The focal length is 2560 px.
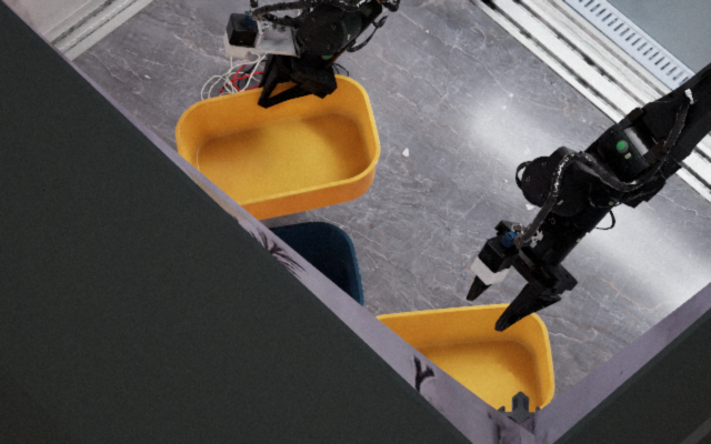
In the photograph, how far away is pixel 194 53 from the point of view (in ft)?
11.30

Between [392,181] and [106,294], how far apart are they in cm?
74.2

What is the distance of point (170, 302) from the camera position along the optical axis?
2.48 meters

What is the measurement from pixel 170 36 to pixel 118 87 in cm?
10.6

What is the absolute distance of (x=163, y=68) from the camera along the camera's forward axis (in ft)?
11.27

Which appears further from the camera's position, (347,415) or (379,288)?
(379,288)

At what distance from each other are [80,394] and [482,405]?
1061mm

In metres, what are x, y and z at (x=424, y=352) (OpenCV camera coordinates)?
(0.086, 0.162, 3.185)

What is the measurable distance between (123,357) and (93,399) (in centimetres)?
25.5

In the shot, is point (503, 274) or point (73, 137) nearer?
point (73, 137)

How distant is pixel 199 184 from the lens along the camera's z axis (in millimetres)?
2240

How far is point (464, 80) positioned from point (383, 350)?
1.27 meters

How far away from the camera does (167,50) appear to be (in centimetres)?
344.9

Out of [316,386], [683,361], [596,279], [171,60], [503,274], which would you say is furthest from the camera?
[171,60]

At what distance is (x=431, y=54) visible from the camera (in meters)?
3.43

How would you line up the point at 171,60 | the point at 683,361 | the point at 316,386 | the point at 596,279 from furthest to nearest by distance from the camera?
the point at 171,60
the point at 596,279
the point at 316,386
the point at 683,361

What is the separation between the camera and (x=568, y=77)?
11.137 feet

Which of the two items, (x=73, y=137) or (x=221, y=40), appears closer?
(x=73, y=137)

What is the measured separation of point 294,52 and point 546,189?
1.390 ft

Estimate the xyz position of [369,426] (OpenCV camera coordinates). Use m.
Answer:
(0.012, 0.178, 2.230)

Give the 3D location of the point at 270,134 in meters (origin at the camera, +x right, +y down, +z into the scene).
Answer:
(-0.107, -0.110, 3.232)

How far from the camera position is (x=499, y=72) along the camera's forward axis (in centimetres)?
340.7

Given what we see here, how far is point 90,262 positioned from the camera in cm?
262.8
